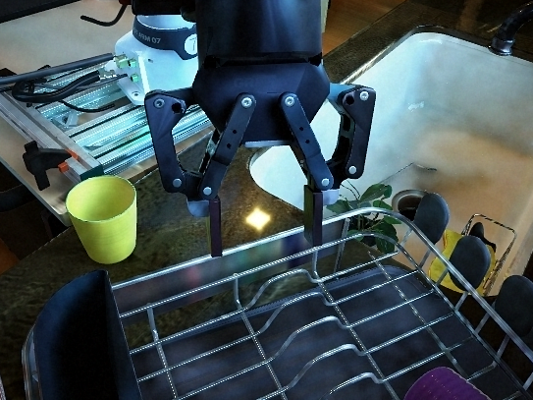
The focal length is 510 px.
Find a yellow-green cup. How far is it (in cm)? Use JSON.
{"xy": [97, 227], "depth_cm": 55.0}
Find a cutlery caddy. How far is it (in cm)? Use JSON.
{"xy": [62, 333], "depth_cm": 40.9}
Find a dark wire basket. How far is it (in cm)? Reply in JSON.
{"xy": [501, 264], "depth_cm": 73.9}
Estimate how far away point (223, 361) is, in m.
0.494
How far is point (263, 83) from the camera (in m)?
0.303
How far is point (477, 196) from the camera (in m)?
1.086
